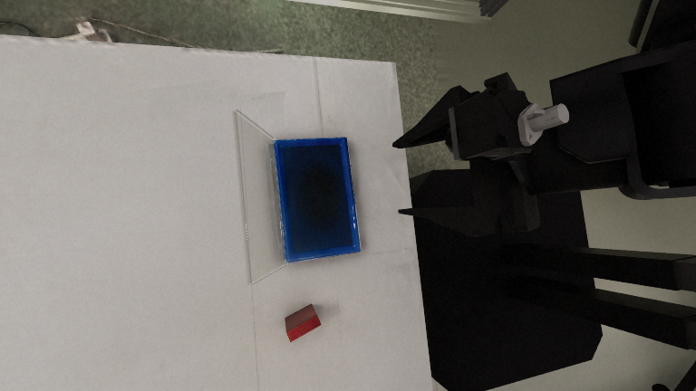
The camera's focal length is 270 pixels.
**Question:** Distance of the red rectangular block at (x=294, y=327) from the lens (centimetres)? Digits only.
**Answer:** 25.6

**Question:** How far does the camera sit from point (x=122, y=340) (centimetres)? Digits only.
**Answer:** 25.4

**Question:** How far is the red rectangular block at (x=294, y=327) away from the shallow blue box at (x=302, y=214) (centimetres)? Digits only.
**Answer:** 11.1

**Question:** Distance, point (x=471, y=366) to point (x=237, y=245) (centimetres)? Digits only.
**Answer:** 74.1

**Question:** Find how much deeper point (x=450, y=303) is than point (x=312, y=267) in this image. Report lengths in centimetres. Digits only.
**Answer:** 41.8

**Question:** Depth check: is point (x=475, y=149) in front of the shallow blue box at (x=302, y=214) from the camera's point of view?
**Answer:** Yes

